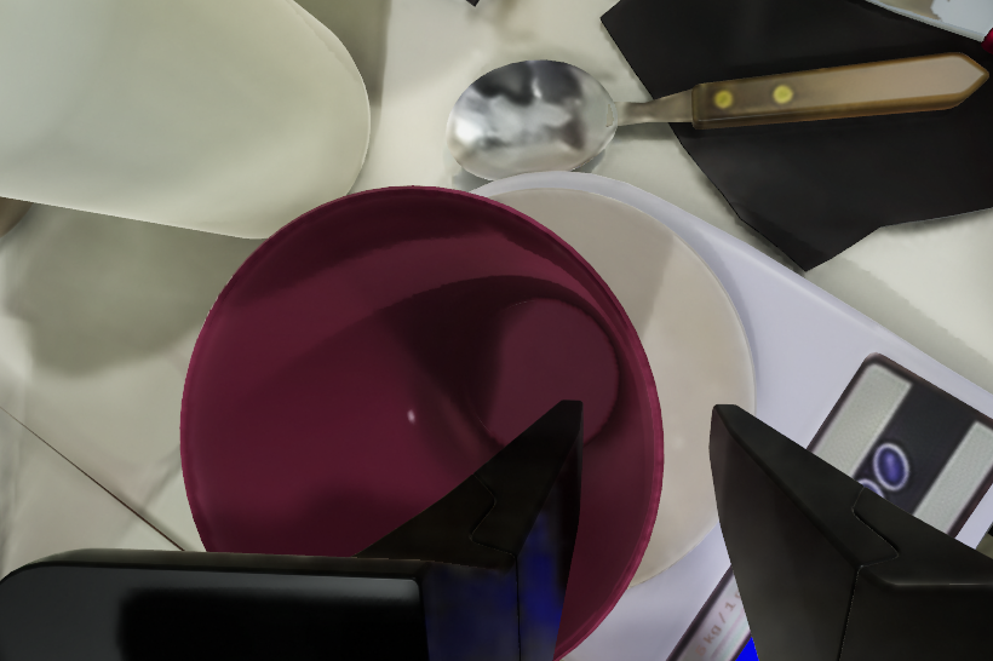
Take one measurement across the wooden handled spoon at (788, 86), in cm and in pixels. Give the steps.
Real size ≈ 18.8 cm
Opposite edges: (446, 128), (978, 64)
Size in pixels = sqrt((978 - 446)^2 + (128 - 64)^2) = 536 px
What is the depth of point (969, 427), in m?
0.20
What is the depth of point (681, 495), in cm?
19.9
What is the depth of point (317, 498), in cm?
13.4
